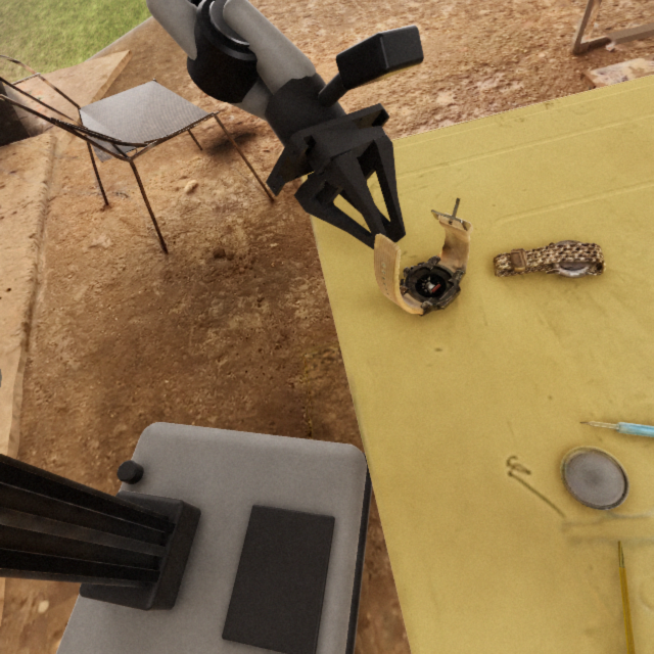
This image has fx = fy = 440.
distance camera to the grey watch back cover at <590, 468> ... 28 cm
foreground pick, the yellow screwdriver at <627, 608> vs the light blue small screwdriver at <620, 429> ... the yellow screwdriver
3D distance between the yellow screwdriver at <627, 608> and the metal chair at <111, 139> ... 136 cm
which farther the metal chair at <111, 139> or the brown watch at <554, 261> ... the metal chair
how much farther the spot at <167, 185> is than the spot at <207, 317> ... 36 cm
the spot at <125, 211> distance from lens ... 158 cm
